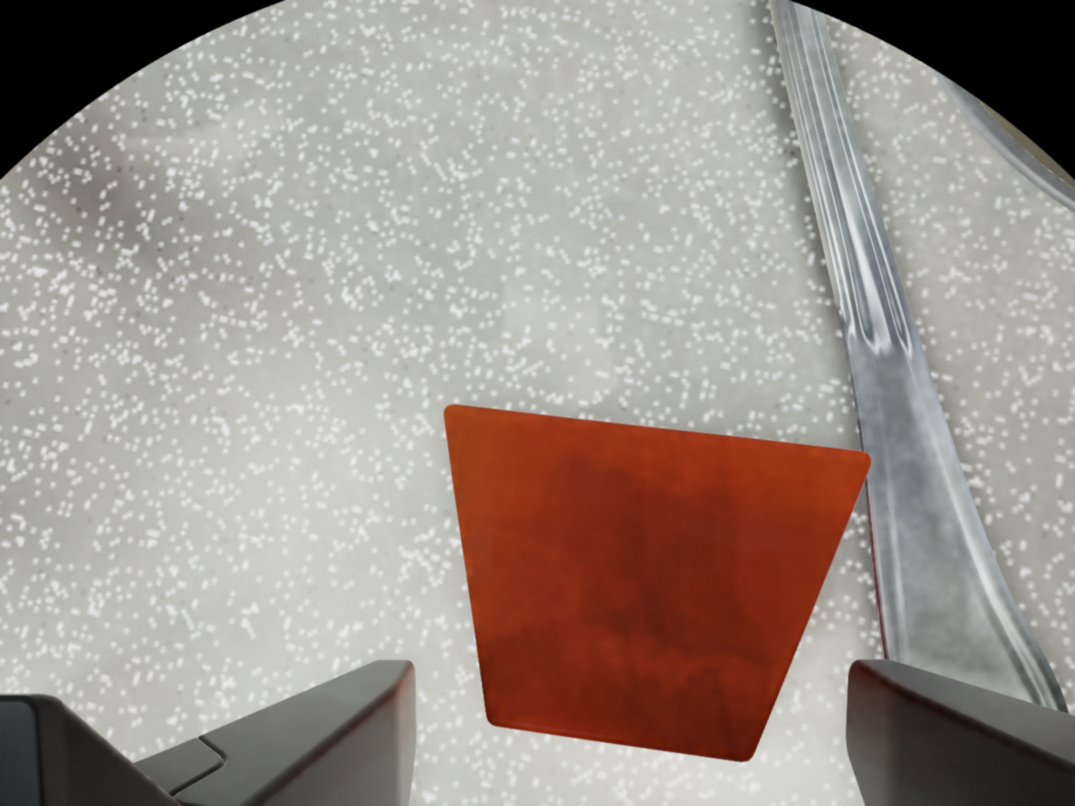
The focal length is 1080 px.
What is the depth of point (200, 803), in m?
0.067
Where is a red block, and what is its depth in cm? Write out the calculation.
Position in the image: (697, 585)
Edges: (465, 567), (813, 607)
Size in the image = √((813 − 465)² + (607 − 567)²) = 350 px
Physical size ≈ 3.4 cm
Depth = focal length × physical size / size in the image = 1080 × 3.4 / 350 = 10.5 cm
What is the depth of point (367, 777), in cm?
9.2
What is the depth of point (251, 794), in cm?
6.9
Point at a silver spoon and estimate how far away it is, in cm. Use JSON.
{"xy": [953, 605], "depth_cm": 13.8}
